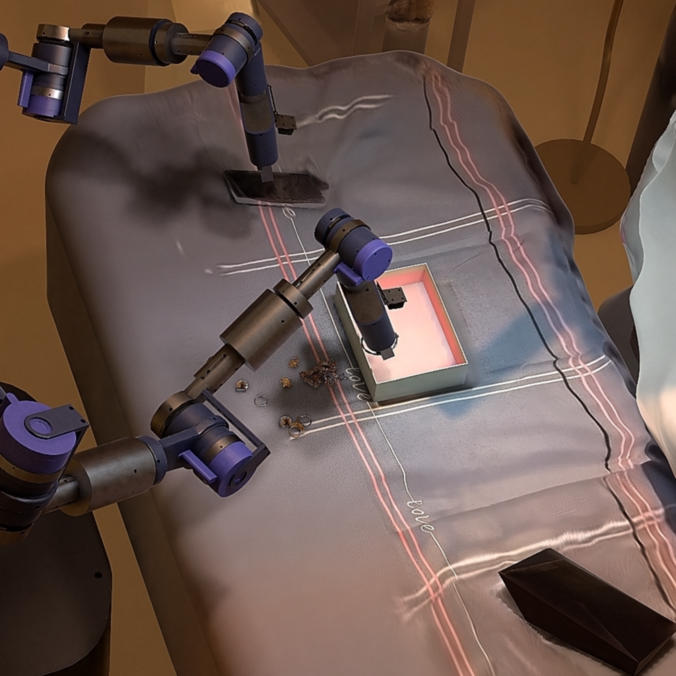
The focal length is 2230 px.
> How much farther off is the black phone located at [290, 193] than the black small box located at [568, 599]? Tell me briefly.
About 1.6 ft further away.
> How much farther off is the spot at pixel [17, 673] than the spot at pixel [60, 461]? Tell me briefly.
About 2.6 ft further away.
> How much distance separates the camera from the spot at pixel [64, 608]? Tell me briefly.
Close to 11.6 ft.
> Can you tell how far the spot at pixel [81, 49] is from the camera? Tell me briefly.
Roughly 11.3 ft.
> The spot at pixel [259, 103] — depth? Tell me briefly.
11.1 ft or so.
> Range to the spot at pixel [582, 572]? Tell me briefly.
Approximately 10.5 ft.
